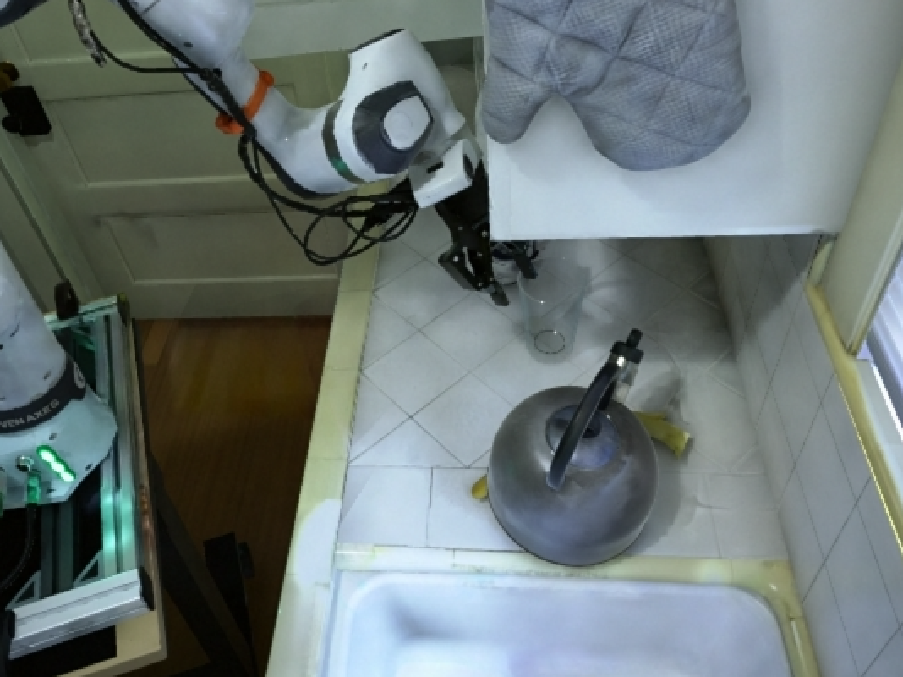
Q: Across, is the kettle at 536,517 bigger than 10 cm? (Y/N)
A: Y.
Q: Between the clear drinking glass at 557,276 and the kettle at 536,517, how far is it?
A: ~35.0 cm.
